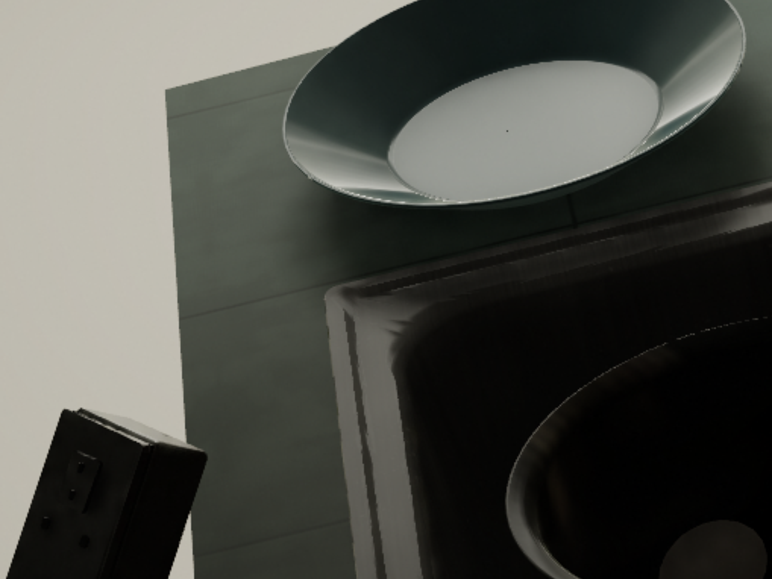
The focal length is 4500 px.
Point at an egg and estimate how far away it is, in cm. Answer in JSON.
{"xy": [719, 544], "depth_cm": 206.2}
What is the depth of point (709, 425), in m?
2.080
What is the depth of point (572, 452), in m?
2.033
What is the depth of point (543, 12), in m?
2.304
